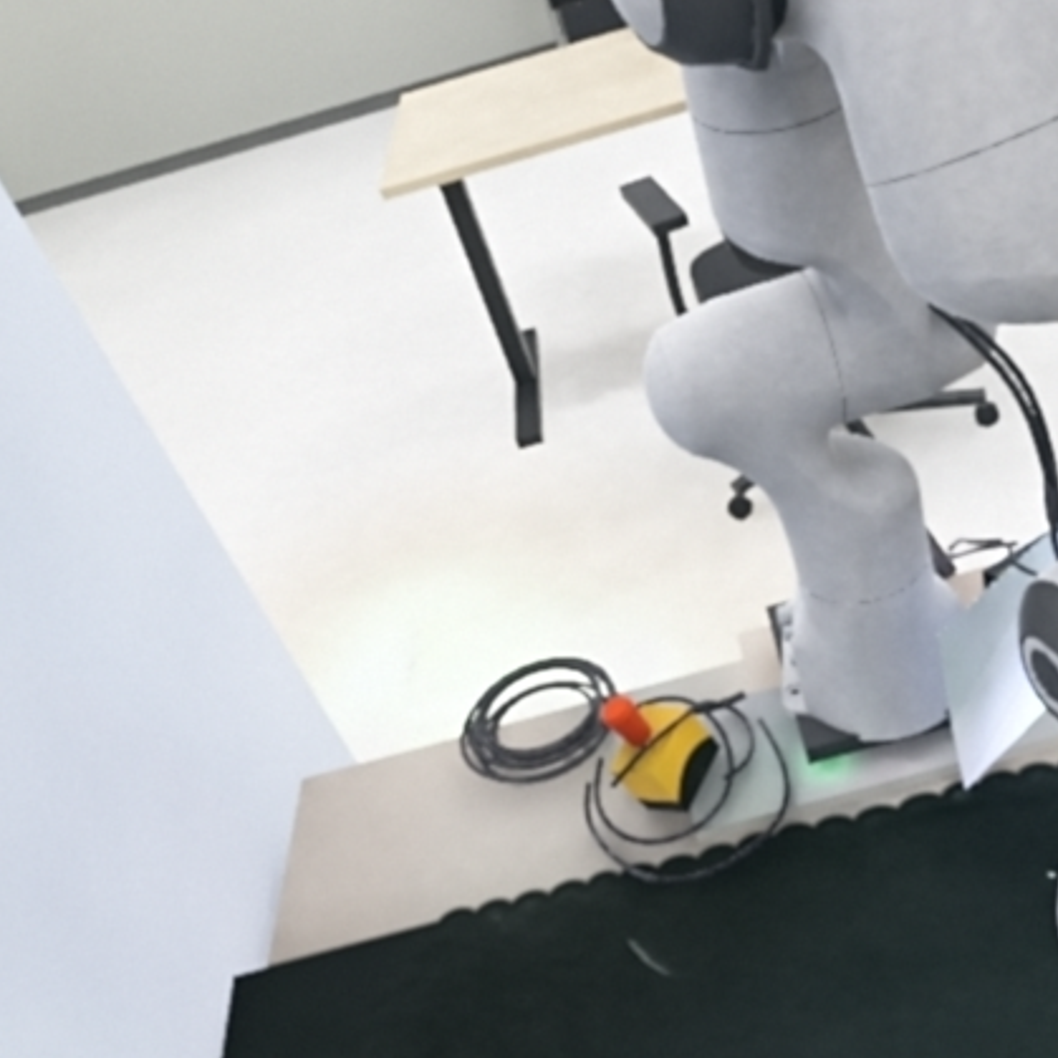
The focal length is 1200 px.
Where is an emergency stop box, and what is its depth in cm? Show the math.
Location: (670, 761)
Edge pixels: (643, 805), (711, 737)
Size in the image = √((711 − 643)² + (805 − 737)²) = 96 px
Physical size ≈ 8.3 cm
Distance = focal length × physical size / size in the image = 1200 × 8.3 / 96 = 103.8 cm
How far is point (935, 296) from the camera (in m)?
0.551
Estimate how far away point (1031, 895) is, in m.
0.906
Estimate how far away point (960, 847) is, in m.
0.954
